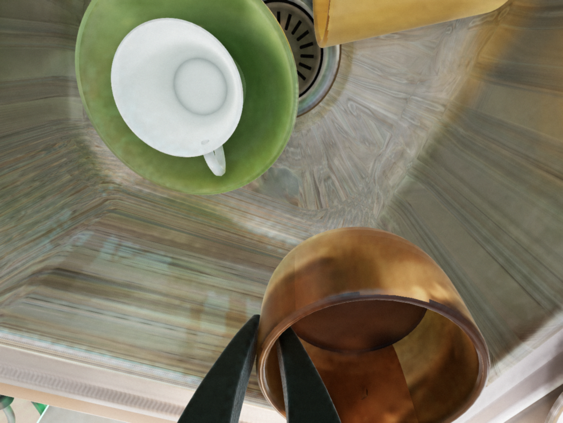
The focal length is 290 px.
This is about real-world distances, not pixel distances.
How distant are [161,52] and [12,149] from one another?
0.140 m

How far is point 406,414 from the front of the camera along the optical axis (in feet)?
0.517

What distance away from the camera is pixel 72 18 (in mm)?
235

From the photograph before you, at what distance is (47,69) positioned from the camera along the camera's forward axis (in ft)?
0.773

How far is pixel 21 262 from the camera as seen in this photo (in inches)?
8.32

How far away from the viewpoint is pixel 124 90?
0.197 metres

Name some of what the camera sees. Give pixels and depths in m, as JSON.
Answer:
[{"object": "white cup", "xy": [185, 69], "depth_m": 0.255}]

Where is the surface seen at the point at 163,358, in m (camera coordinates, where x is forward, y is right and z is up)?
(0.195, -0.079, -0.099)

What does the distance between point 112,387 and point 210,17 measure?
0.285 meters

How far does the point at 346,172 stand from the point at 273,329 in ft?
0.729

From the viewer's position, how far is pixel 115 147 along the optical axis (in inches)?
8.79

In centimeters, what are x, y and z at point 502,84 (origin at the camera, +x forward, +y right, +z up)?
(22.2, 17.0, 9.7)

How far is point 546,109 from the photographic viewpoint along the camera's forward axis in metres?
0.182

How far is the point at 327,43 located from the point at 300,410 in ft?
0.684

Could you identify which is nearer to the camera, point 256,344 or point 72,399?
point 256,344

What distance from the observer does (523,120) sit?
0.196 m

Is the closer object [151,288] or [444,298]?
[444,298]

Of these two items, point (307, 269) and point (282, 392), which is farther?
point (282, 392)
